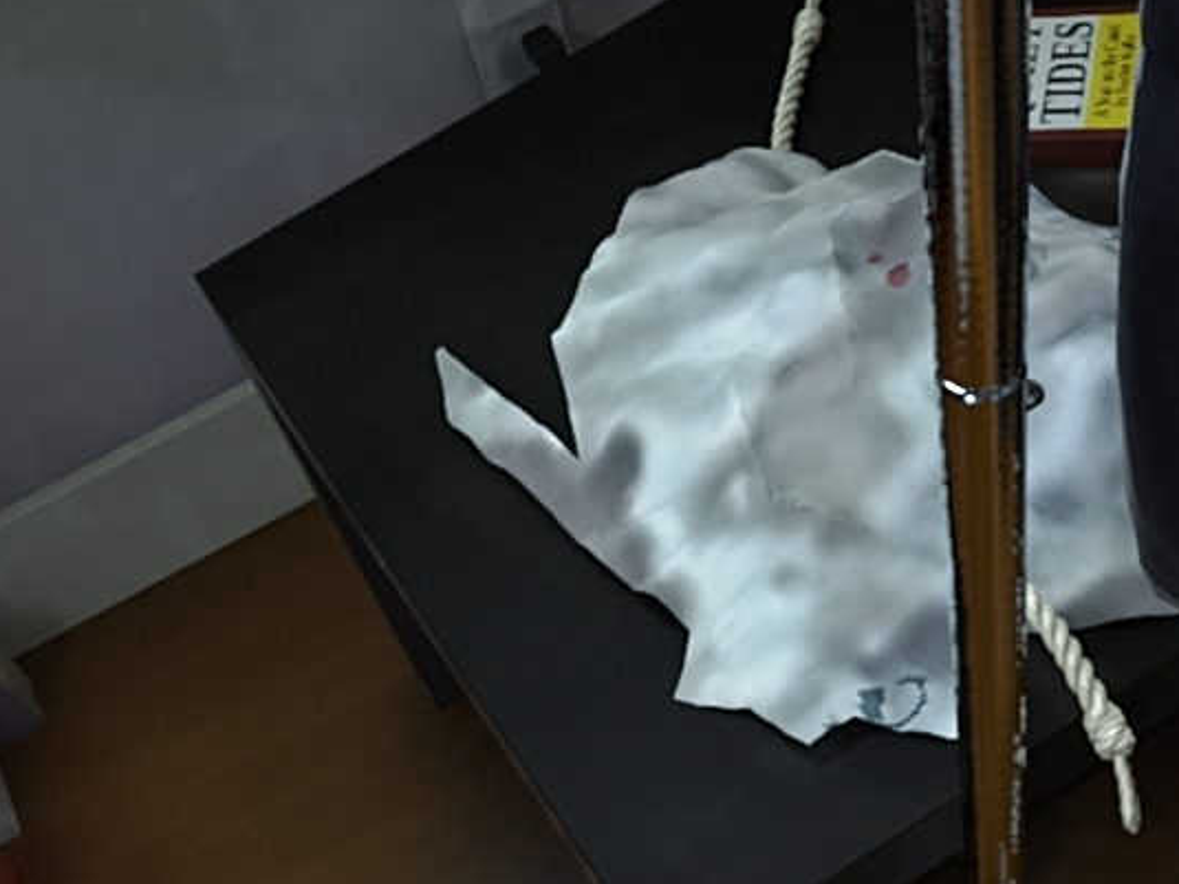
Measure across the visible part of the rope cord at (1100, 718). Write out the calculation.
Actual size: about 9.4 cm
Edge pixels: (1045, 599), (1139, 802)
Apparent size = sqrt((1139 - 1045)^2 + (802 - 599)^2) = 224 px
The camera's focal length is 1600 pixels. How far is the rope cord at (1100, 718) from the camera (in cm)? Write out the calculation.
Distance = focal length * actual size / apparent size = 1600 * 9.4 / 224 = 67.1 cm
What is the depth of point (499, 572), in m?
0.79
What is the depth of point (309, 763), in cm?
131.8
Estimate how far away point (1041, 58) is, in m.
0.86
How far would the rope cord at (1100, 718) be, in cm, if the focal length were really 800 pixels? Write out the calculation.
Distance = focal length * actual size / apparent size = 800 * 9.4 / 224 = 33.6 cm
